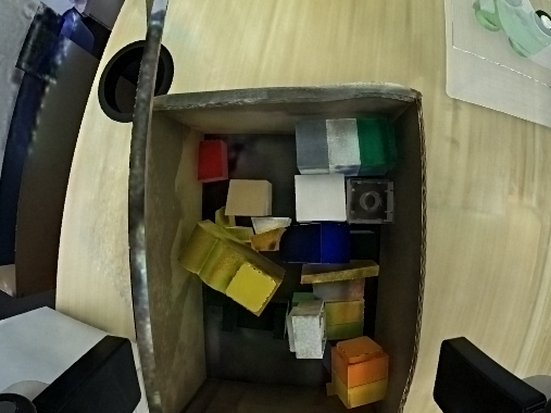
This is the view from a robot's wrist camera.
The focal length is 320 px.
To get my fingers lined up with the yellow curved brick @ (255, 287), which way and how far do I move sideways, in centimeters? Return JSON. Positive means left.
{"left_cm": 1.7}
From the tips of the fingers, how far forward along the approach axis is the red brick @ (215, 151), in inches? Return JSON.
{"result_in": 6.6}
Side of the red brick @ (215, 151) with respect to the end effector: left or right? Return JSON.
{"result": "left"}
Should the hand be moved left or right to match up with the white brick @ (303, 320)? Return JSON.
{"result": "right"}
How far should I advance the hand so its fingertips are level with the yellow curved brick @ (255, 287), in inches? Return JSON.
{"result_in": 4.6}
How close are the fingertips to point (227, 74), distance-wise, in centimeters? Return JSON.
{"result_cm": 25.9}
